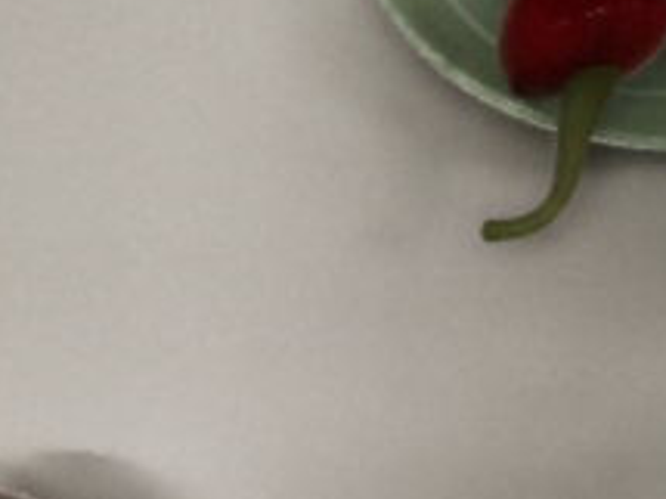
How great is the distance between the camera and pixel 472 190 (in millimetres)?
226

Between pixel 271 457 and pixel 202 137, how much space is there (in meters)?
0.117

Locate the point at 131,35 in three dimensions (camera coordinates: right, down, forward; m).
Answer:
(-0.081, -0.081, 0.240)

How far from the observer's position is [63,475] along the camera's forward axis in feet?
0.621

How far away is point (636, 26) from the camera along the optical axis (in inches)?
7.30

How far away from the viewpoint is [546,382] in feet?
0.682

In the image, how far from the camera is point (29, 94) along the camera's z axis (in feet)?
0.763

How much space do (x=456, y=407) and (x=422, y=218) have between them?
0.063 m

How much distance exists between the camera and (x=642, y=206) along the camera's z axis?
22.6cm

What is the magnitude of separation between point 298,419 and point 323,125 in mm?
103

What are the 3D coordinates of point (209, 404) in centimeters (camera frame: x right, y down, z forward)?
(-4.4, 5.3, 20.0)

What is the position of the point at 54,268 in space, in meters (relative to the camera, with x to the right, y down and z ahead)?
(-0.106, 0.006, 0.212)

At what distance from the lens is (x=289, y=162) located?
227mm

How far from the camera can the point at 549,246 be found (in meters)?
0.221

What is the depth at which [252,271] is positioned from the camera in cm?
21.5

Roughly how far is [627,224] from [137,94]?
16.9 centimetres
